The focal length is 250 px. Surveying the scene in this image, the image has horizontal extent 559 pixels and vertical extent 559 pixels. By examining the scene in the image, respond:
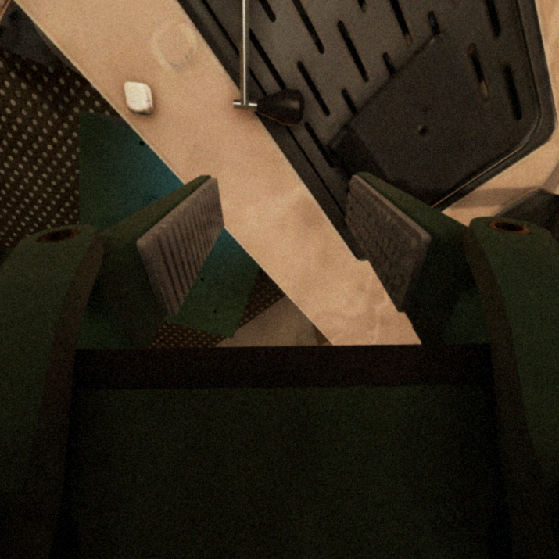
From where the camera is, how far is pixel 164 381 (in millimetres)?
25

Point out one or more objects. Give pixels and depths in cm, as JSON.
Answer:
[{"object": "black coffee scale", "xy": [407, 134], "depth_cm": 19.7}, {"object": "small white block", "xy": [134, 90], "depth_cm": 18.8}]

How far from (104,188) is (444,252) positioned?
0.866 metres

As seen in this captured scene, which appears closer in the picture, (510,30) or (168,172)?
(510,30)

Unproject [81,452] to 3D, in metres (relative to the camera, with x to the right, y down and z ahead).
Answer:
(-0.015, 0.013, 0.019)

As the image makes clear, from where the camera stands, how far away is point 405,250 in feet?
0.202

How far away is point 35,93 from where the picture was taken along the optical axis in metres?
0.859

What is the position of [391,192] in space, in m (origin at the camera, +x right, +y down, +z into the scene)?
(0.036, -0.028, 0.080)

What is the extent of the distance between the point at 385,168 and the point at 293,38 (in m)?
0.116

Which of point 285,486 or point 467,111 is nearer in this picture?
point 285,486

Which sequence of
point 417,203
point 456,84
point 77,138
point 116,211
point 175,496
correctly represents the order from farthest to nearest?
point 77,138, point 116,211, point 456,84, point 417,203, point 175,496

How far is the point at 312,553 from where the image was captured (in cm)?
1.4

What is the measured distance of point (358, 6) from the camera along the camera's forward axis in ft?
0.581

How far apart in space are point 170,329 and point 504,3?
1449mm

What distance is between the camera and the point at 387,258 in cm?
7.2

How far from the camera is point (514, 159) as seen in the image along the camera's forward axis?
8.81 inches

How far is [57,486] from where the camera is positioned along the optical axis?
0.65 inches

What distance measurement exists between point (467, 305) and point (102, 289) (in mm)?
65
